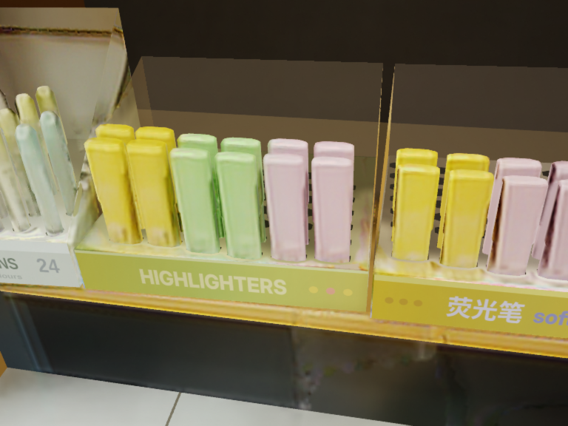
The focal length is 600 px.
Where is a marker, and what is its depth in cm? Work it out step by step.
Pixel: (279, 193)
Edges: (266, 207), (306, 206)
Span in the image = sqrt((306 - 266)^2 + (207 - 206)^2) = 40 px
Physical span: about 2.2 cm
Depth = focal length * physical span / span in the image = 600 * 2.2 / 40 = 33.0 cm
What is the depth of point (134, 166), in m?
0.333
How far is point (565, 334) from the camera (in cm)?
32.9
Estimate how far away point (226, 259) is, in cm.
34.8
